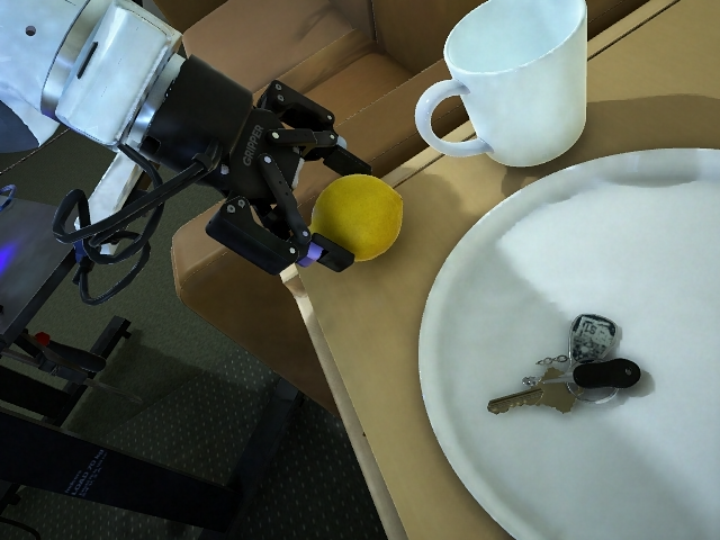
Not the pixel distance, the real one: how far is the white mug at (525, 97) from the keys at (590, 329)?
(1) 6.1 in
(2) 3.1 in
1
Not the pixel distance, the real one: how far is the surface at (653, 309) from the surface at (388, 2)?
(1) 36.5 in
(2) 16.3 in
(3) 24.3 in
1
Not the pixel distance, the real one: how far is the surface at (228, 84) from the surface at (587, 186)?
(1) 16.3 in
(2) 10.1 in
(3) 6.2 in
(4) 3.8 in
2
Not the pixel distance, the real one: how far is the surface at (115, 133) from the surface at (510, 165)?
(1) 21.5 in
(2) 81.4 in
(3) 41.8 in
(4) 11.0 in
4
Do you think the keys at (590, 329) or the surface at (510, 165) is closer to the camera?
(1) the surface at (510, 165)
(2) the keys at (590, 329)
2
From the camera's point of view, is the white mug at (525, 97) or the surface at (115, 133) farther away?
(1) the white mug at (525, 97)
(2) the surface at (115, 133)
1
